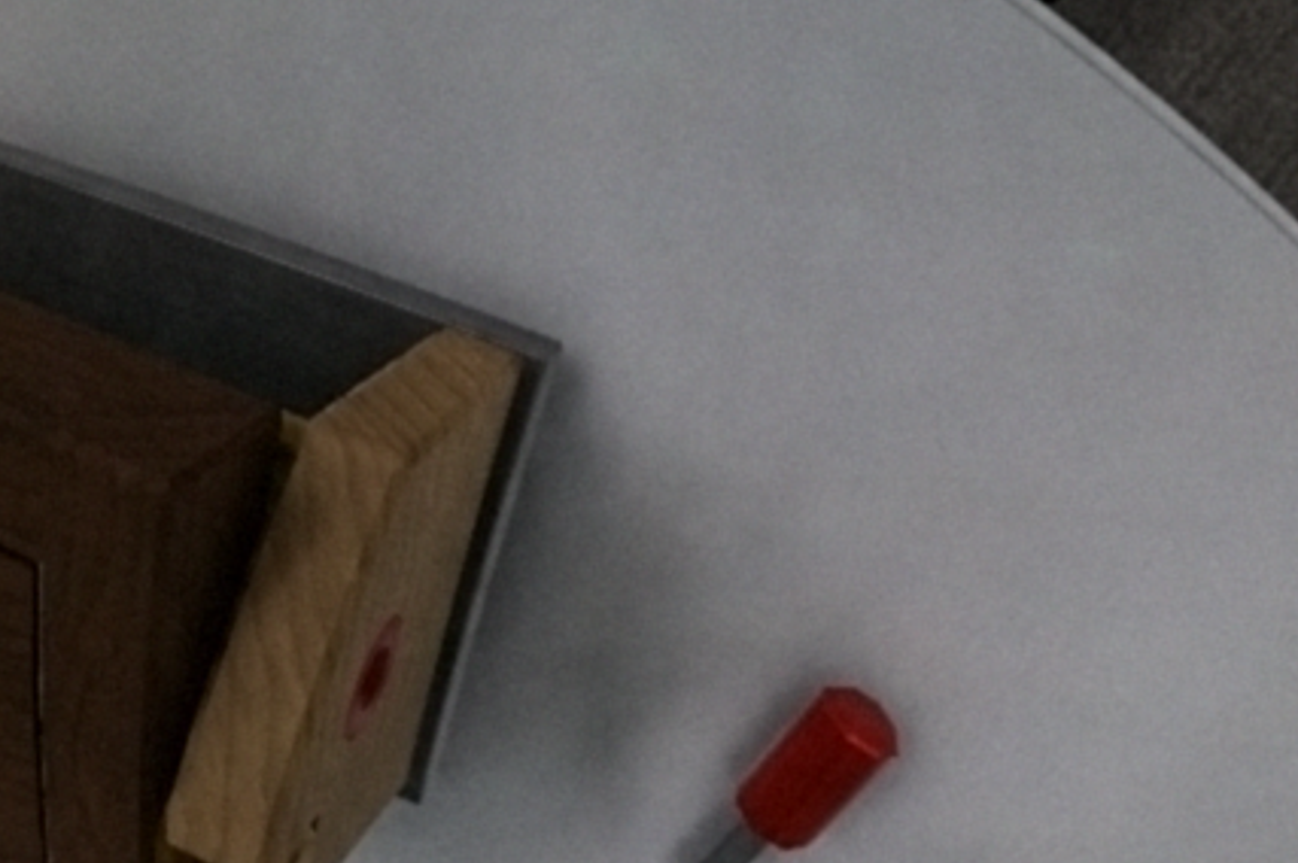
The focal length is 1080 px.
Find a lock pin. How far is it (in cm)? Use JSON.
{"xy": [831, 773], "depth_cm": 17.3}
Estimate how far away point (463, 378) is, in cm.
13.8
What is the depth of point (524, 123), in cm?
15.0
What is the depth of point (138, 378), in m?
0.105
